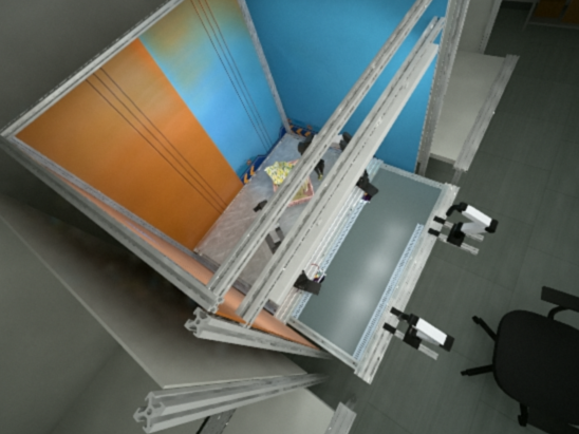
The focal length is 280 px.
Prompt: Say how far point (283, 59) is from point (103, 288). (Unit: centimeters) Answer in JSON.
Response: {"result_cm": 151}

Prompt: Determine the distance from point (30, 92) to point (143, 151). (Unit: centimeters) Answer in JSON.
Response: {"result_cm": 110}

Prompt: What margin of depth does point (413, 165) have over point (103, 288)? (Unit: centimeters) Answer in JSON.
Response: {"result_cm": 100}

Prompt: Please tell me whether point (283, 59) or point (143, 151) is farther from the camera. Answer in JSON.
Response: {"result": "point (283, 59)"}

